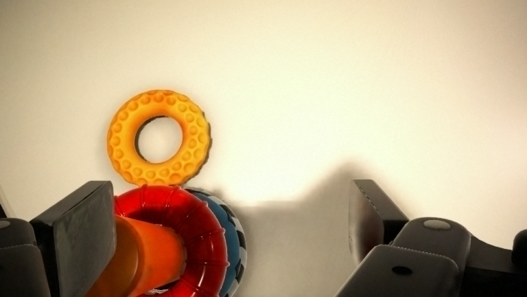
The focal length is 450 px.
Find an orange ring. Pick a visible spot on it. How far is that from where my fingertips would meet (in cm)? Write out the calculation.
Where the fingertips would meet: pixel (235, 208), depth ~ 13.6 cm
Orange ring: pixel (138, 168), depth ~ 36.7 cm
Forward = object depth - fingertip depth = 36.7 - 13.6 = 23.1 cm
Right of the fingertips ~ -9.5 cm
Down from the fingertips ~ -0.2 cm
Total distance = sqrt(forward**2 + right**2 + down**2) = sqrt(23.1**2 + (-9.5)**2 + (-0.2)**2) = 25.0 cm
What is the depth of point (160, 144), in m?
0.399
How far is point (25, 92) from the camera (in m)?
0.412
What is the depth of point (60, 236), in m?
0.094
